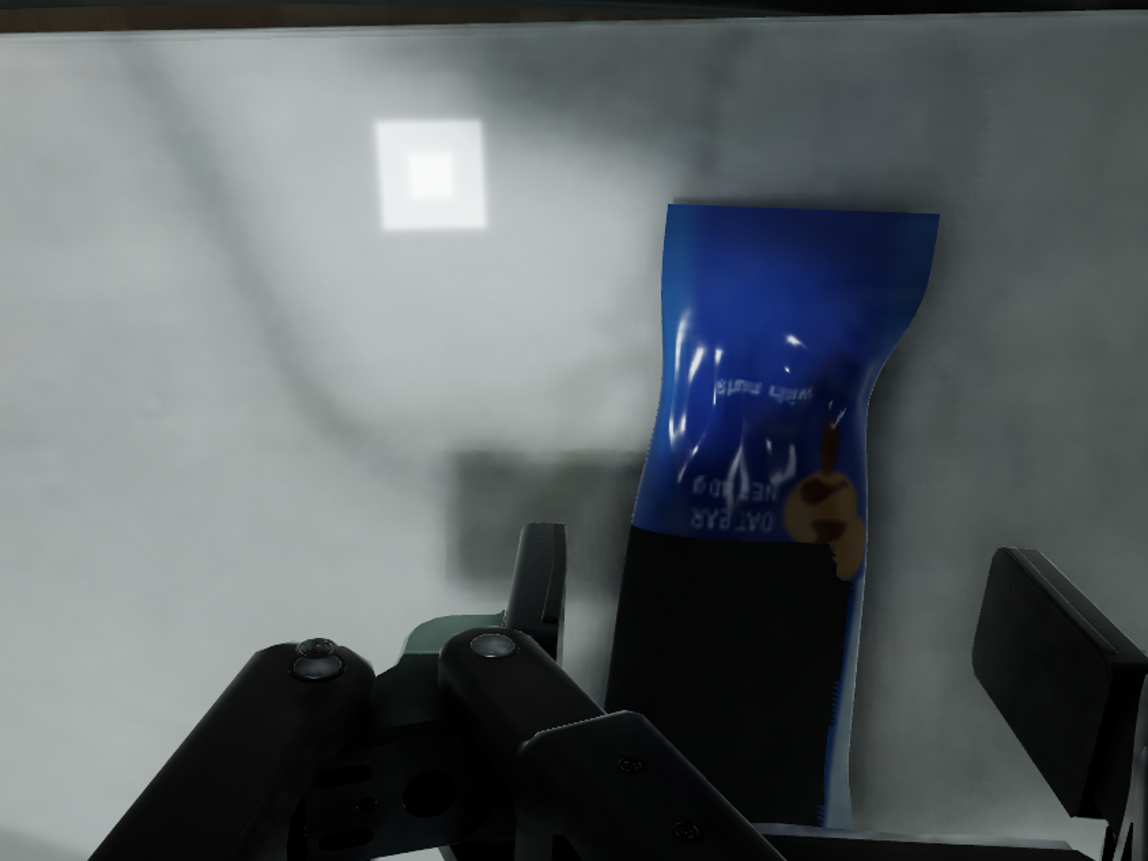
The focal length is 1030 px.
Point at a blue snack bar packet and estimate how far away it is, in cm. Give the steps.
Location: (755, 422)
Edges: (637, 491), (867, 521)
Size in pixels = sqrt((867 - 637)^2 + (521 - 491)^2) = 232 px
Real size: about 4.0 cm
Depth = focal length * real size / size in pixels = 1030 * 4.0 / 232 = 17.8 cm
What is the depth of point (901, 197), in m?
0.171
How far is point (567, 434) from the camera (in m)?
0.184
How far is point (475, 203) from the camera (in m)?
0.172
